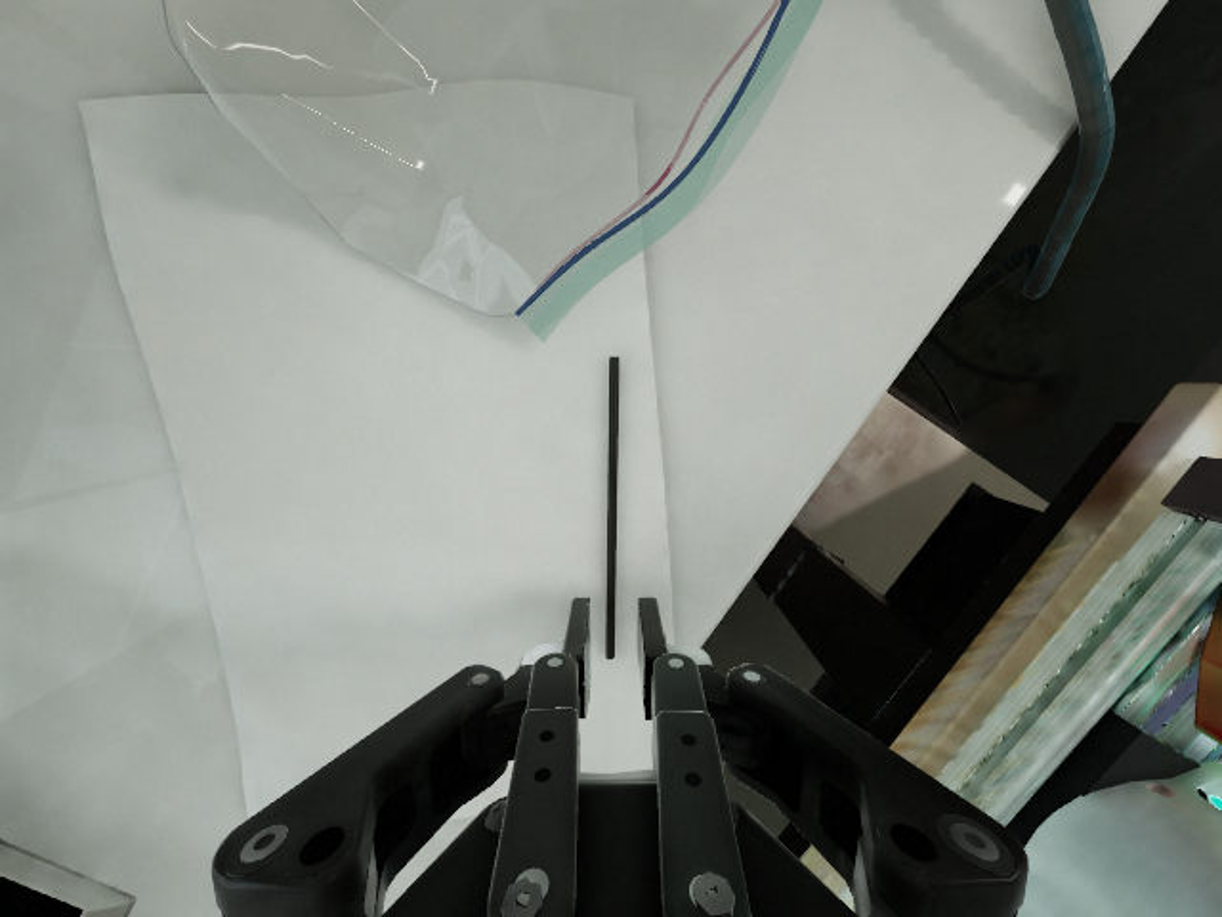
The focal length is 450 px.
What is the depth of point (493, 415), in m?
0.169
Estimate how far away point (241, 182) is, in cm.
15.3
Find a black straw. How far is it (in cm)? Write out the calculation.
Location: (611, 383)
Endpoints: (609, 658), (614, 357)
Apparent span = sqrt((614 - 609)^2 + (658 - 357)^2) = 301 px
True span: about 11.9 cm
Depth = focal length * true span / apparent span = 450 * 11.9 / 301 = 17.8 cm
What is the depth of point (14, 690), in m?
0.189
